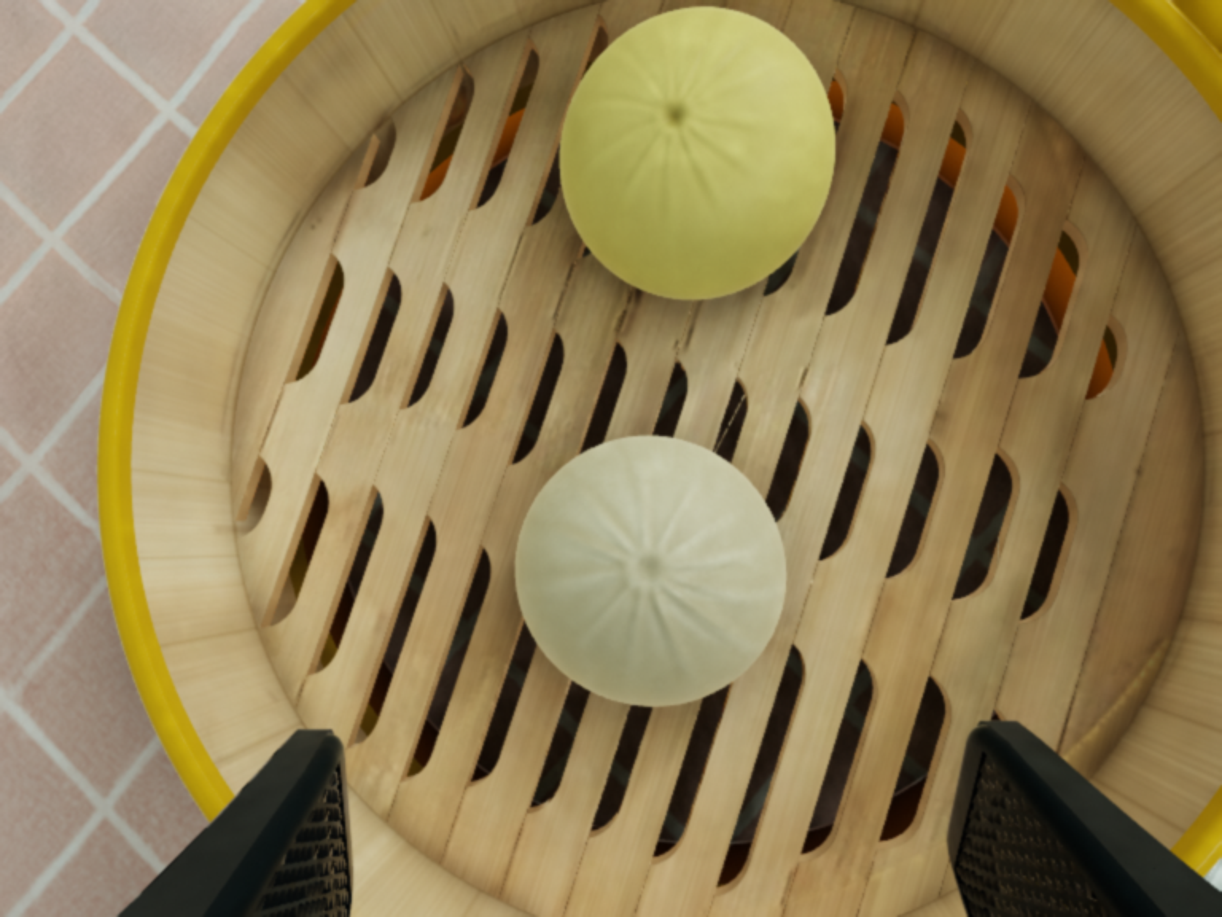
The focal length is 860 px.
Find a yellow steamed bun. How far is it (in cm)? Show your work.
Pixel: (691, 129)
Opposite edges: (697, 6), (697, 298)
Span in the image = 298 - 6 = 292 px
Actual span ≈ 5.4 cm
Distance = focal length × actual span / span in the image = 860 × 5.4 / 292 = 15.9 cm
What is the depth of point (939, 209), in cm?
21.3
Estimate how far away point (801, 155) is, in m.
0.157
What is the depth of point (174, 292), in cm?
16.9
